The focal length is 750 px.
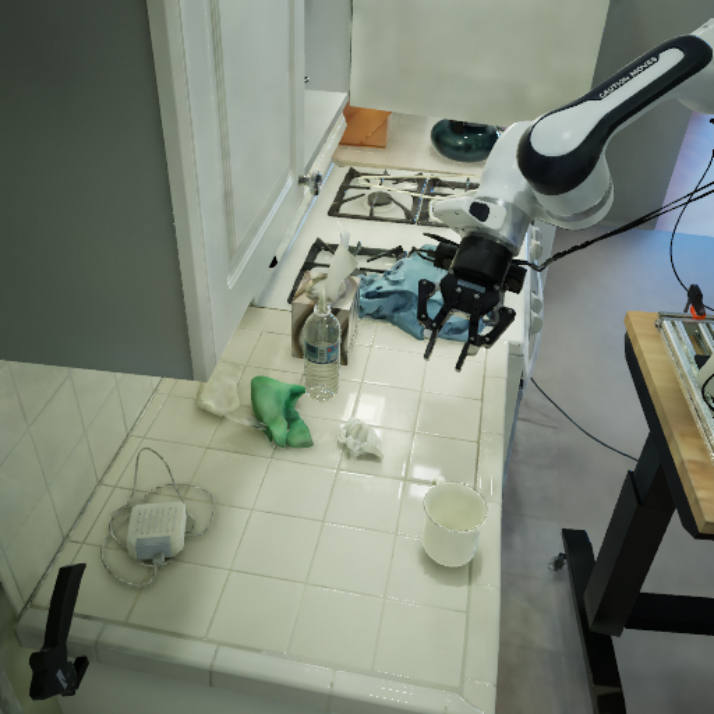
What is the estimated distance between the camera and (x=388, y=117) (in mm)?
2184

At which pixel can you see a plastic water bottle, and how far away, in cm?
[325,332], 124.9 cm

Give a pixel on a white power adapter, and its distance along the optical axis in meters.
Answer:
(168, 519), 1.086 meters

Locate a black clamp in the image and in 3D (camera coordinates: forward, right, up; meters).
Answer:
(52, 671), at (0.896, -0.362, -0.374)

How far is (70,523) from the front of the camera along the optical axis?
110.6cm

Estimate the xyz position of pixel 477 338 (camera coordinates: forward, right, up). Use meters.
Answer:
(0.991, 0.159, 0.025)

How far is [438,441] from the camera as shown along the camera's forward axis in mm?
1283

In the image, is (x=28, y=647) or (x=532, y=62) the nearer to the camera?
(x=28, y=647)

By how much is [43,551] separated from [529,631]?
1.41m

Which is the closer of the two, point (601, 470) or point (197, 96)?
point (197, 96)

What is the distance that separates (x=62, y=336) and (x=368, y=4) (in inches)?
29.74

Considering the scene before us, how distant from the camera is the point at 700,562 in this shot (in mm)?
2223

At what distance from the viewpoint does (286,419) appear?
4.232ft

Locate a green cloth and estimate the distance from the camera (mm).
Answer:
[264,395], 1287 mm

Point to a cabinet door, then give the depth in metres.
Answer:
[232, 234], 0.681 metres

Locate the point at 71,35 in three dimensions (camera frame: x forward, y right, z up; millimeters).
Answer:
(507, -192, 216)

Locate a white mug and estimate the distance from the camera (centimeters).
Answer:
(449,515), 111.0 centimeters

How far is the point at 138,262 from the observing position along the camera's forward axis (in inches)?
24.23

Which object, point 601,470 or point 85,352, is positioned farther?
point 601,470

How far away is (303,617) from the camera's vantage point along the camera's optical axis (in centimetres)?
101.0

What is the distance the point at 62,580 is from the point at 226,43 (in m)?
0.66

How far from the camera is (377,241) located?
1829 millimetres

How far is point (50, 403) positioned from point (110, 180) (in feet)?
1.71
